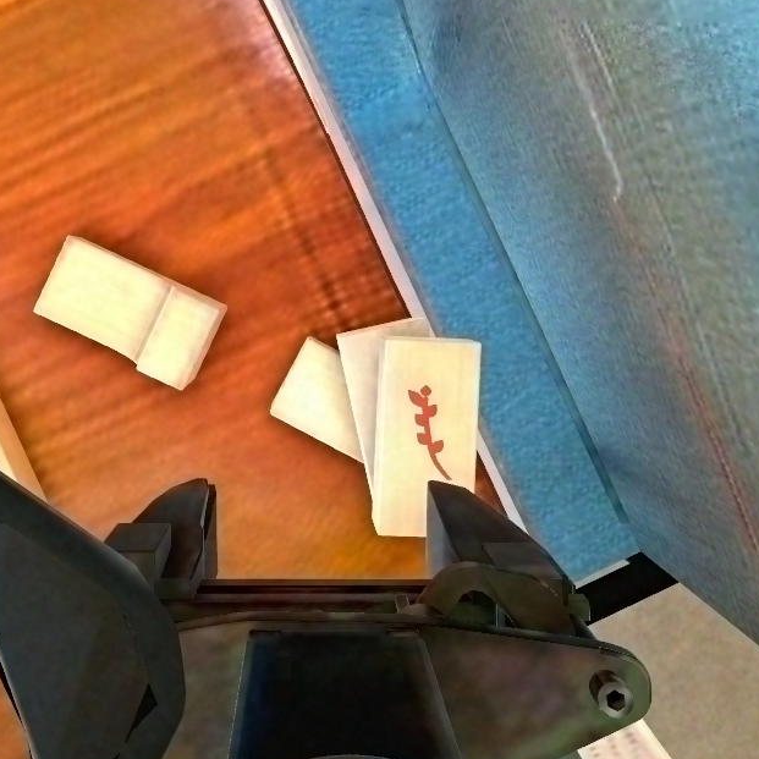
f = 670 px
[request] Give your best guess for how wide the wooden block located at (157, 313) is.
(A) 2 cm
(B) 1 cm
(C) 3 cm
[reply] C
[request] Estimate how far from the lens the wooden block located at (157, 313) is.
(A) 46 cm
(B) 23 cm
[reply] B
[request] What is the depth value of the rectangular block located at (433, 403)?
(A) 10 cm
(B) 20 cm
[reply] B
